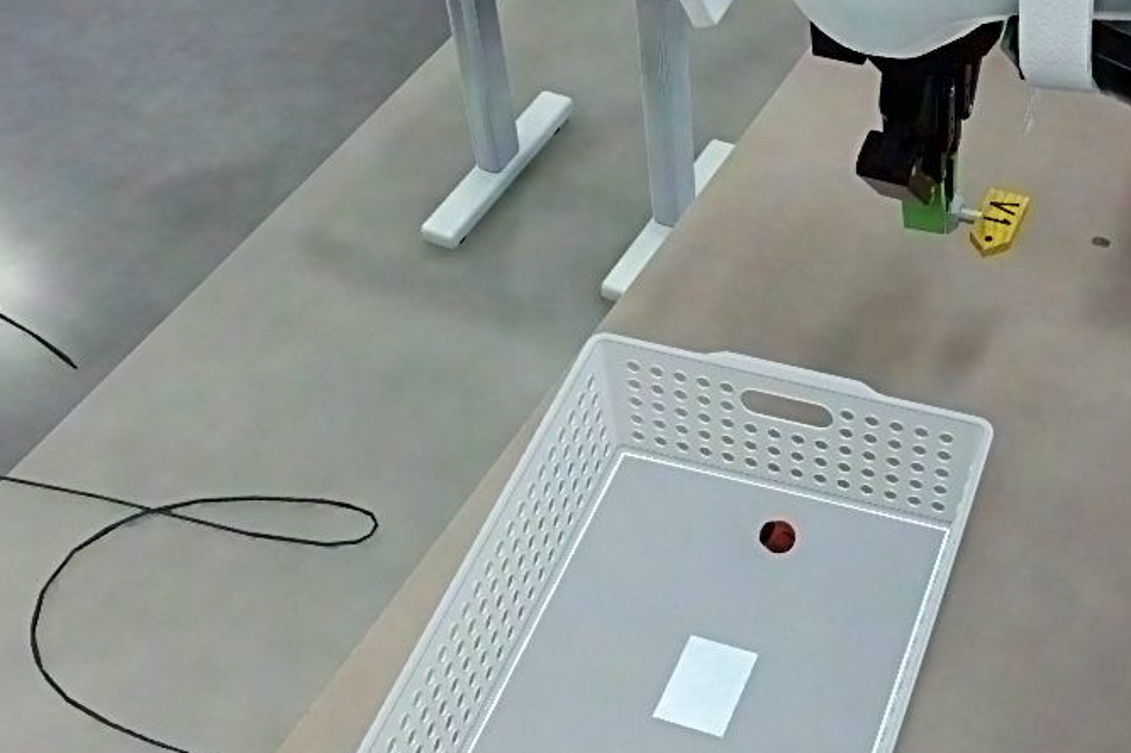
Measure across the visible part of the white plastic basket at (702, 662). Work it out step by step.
Real size ≈ 22.1 cm
Edges: (459, 567), (907, 709)
Size in the image = √((907 − 459)² + (709 − 567)²) = 470 px
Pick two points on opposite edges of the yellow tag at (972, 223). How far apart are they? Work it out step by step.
Real size ≈ 3.9 cm
Edges: (946, 223), (1020, 223)
Size in the image = 1020 − 946 = 74 px
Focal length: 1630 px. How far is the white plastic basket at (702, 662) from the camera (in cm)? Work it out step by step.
Distance = focal length × real size / size in the image = 1630 × 22.1 / 470 = 76.6 cm
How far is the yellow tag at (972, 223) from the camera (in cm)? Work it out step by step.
Distance = focal length × real size / size in the image = 1630 × 3.9 / 74 = 85.9 cm
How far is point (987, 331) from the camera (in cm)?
93.9
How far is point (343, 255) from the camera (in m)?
2.36
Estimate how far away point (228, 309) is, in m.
2.29
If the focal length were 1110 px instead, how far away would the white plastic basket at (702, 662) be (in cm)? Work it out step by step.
Distance = focal length × real size / size in the image = 1110 × 22.1 / 470 = 52.2 cm
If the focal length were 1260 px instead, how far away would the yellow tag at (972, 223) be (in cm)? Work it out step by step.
Distance = focal length × real size / size in the image = 1260 × 3.9 / 74 = 66.4 cm
